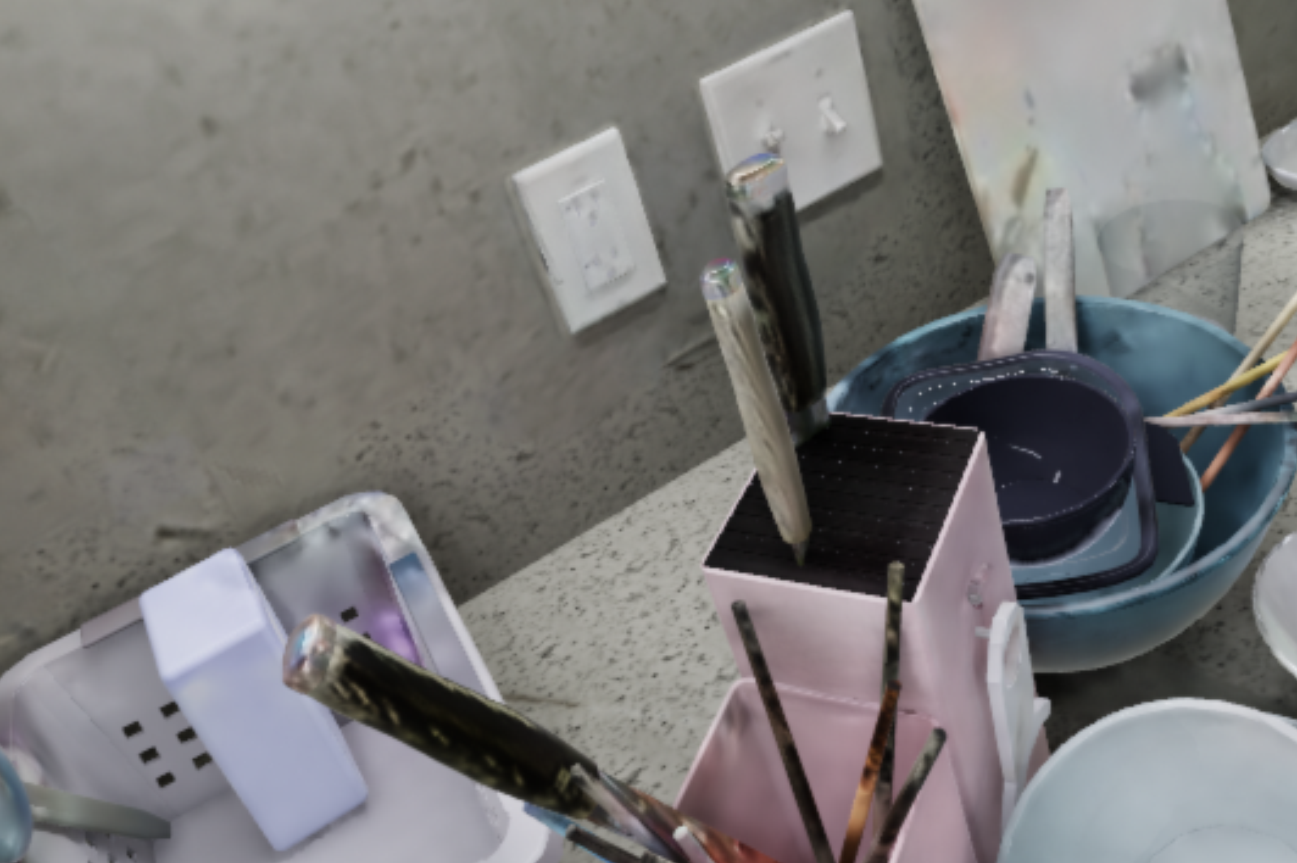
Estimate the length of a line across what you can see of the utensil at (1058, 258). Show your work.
Physical size ≈ 9.9 cm
Opposite edges: (1056, 188), (1062, 348)
Apparent size = √((1062 - 1056)² + (348 - 188)²) = 160 px
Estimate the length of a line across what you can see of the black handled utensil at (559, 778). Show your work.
Physical size ≈ 2.2 cm
Opposite edges: (544, 809), (575, 748)
Apparent size = √((575 - 544)² + (809 - 748)²) = 68 px
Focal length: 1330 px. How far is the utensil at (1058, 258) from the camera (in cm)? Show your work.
Distance = focal length · physical size / apparent size = 1330 · 9.9 / 160 = 82.3 cm
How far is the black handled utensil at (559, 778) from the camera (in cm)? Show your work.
Distance = focal length · physical size / apparent size = 1330 · 2.2 / 68 = 43.0 cm
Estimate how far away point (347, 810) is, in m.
0.74
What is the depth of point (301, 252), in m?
0.73
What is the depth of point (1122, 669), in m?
0.70
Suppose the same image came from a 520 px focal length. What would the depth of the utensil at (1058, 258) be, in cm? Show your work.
Distance = focal length · physical size / apparent size = 520 · 9.9 / 160 = 32.2 cm
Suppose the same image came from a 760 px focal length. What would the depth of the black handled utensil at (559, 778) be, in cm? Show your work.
Distance = focal length · physical size / apparent size = 760 · 2.2 / 68 = 24.6 cm
